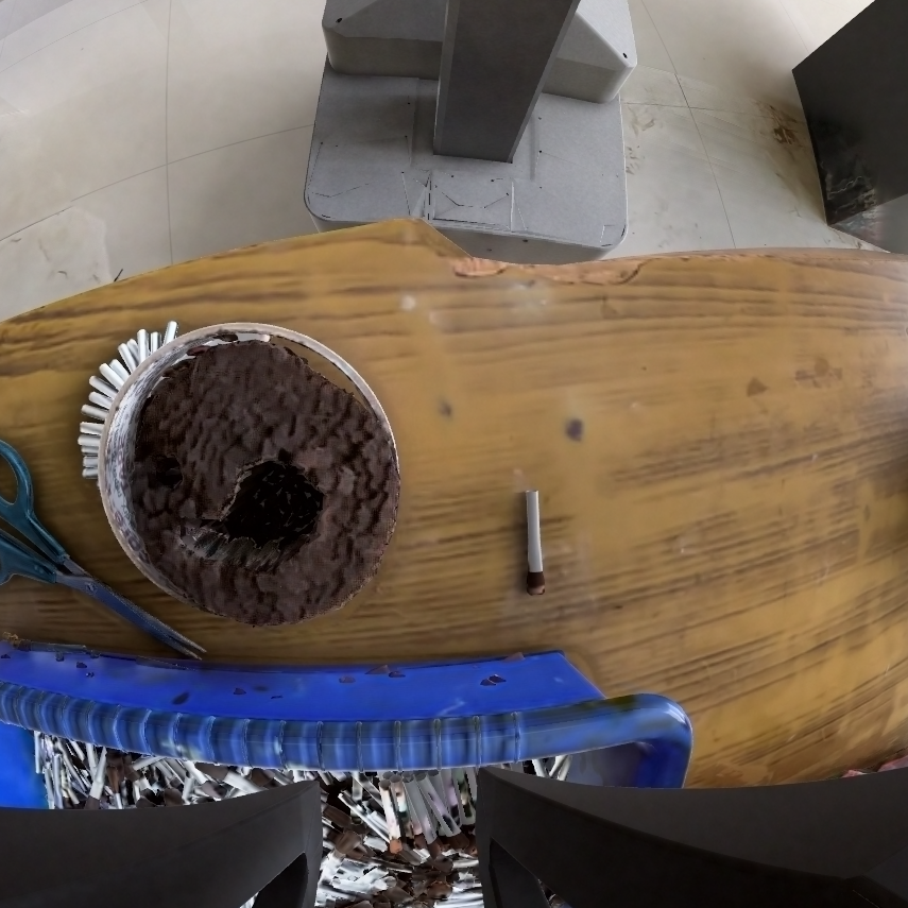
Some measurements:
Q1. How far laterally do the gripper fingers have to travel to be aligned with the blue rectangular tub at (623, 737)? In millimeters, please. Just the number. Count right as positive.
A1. 50

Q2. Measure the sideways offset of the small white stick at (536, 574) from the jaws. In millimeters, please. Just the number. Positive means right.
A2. 45

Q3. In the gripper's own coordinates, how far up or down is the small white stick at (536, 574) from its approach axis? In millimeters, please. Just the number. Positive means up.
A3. 33

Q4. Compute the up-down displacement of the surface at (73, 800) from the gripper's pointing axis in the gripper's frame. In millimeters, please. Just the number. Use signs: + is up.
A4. -74

